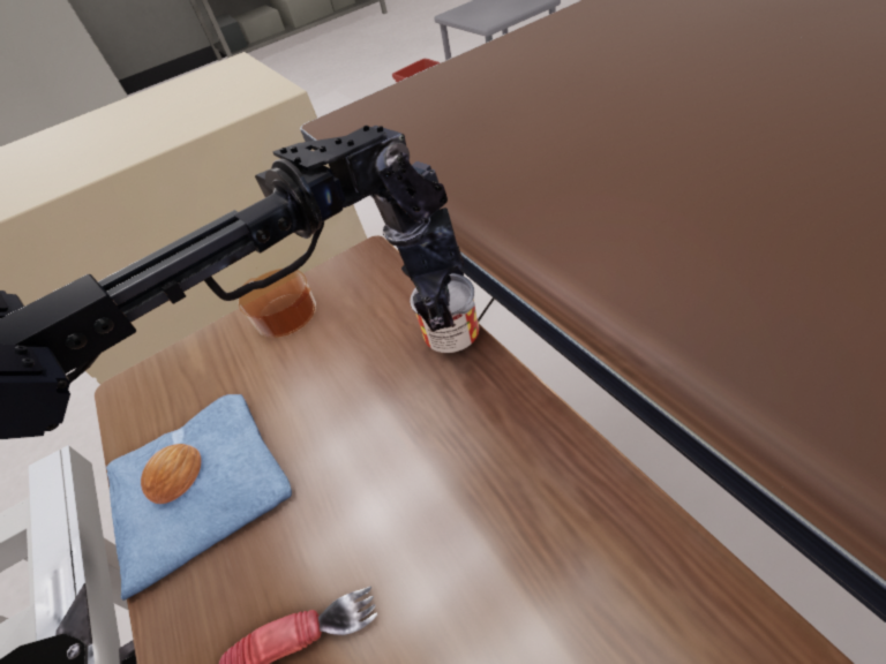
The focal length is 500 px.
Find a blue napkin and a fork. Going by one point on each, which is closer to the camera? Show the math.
Blue napkin: pixel (232, 480), depth: about 45.3 cm
Fork: pixel (303, 633), depth: about 36.0 cm
Comparison: 36.0 < 45.3
Answer: fork
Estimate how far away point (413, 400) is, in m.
0.499
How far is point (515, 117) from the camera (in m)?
0.638
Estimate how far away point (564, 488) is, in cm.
41.1
